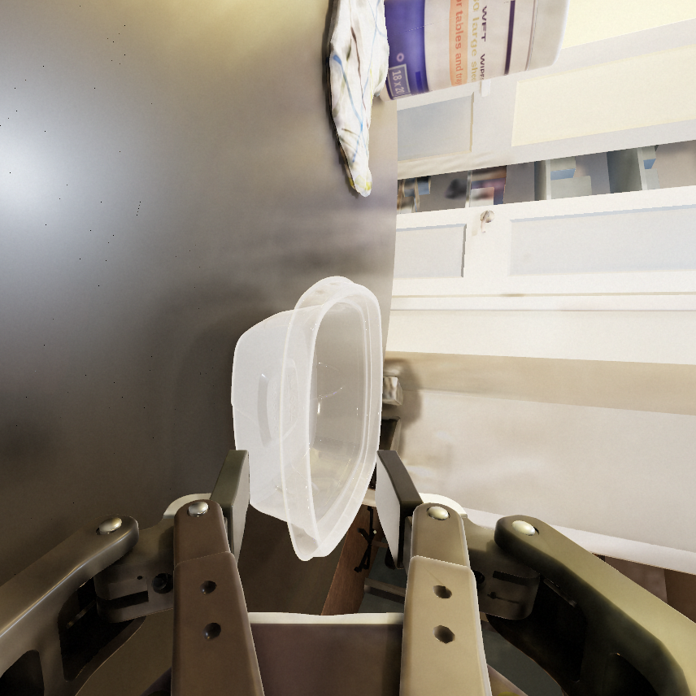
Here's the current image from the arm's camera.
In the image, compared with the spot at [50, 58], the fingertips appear lower.
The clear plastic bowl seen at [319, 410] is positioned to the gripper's right.
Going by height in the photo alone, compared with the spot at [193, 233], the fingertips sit lower.
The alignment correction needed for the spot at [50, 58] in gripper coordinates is 3.4 in left and 5.6 in up.
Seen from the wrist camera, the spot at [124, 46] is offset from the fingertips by 2.9 in left.
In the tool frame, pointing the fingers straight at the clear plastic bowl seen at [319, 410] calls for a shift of 0.4 in right and 1.7 in down.
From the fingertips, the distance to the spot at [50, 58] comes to 6.6 in.
